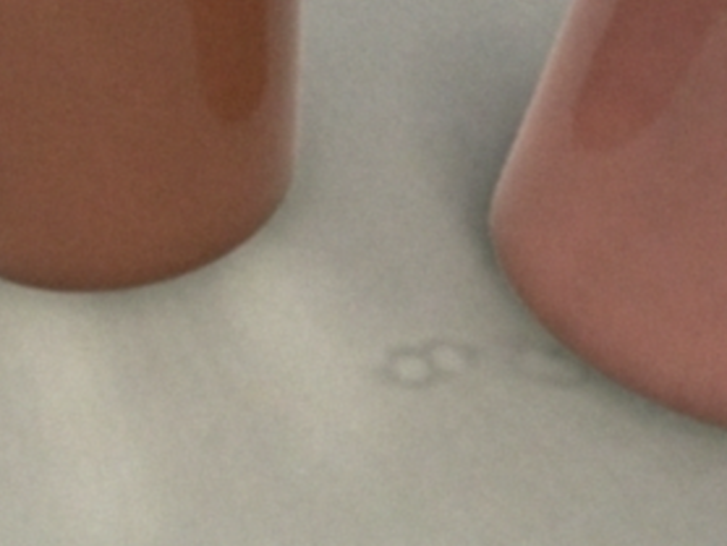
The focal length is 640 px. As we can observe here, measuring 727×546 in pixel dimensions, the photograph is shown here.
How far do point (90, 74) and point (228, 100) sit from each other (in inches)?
0.88

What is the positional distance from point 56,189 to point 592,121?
3.00 inches

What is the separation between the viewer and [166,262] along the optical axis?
0.110 m

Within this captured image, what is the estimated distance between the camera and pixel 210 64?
0.308ft

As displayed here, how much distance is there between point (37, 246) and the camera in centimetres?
9.9

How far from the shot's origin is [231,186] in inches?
4.33

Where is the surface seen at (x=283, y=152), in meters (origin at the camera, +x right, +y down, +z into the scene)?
(-0.017, -0.021, 0.122)

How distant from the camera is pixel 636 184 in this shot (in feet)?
0.316

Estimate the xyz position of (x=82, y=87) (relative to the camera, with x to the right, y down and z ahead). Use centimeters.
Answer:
(-3.9, -2.5, 8.4)

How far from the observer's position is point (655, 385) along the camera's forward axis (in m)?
0.108

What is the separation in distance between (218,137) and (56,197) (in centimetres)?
2.7

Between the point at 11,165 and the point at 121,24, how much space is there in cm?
2.7

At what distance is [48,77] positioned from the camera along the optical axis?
8.2 cm

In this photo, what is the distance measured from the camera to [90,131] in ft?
0.289

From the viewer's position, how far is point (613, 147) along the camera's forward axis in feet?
0.322

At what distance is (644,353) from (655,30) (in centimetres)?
4.4

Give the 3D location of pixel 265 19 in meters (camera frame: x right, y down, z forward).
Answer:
(-0.017, -0.037, 0.100)
